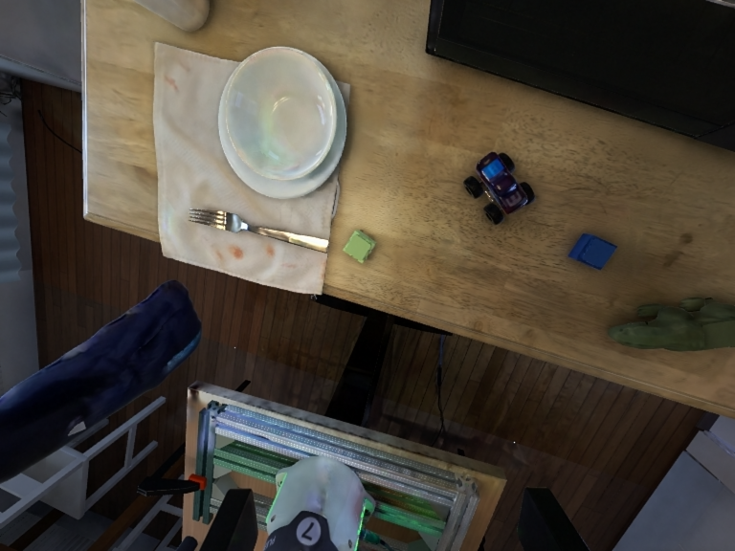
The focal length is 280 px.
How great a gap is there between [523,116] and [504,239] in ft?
0.469

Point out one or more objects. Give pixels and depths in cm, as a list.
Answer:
- blue toy brick (591, 253): 32.8 cm
- fork (233, 219): 41.2 cm
- purple monster truck toy (512, 195): 31.2 cm
- white bowl (279, 130): 37.0 cm
- green dinosaur toy (705, 330): 30.1 cm
- light green toy block (353, 249): 37.4 cm

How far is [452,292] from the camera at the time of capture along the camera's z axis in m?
0.389

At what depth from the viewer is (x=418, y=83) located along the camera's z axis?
1.112 feet

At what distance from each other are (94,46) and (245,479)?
2.564 ft

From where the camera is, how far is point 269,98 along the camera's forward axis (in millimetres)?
357

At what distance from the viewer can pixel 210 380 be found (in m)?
1.651

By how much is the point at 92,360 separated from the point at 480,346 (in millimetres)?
1332

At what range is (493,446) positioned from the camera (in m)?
1.451

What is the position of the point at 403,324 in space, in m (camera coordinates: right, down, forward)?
(0.157, 0.215, 1.240)

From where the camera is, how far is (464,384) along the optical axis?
1397 millimetres

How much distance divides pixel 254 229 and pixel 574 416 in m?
1.652

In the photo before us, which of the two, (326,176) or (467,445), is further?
(467,445)

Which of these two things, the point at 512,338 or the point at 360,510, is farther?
the point at 360,510

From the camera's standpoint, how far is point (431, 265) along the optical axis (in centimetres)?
38.6

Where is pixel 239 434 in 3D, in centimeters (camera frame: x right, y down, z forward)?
(-23.3, 29.1, 51.9)

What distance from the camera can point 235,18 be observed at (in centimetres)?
35.6

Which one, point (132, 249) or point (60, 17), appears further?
point (132, 249)
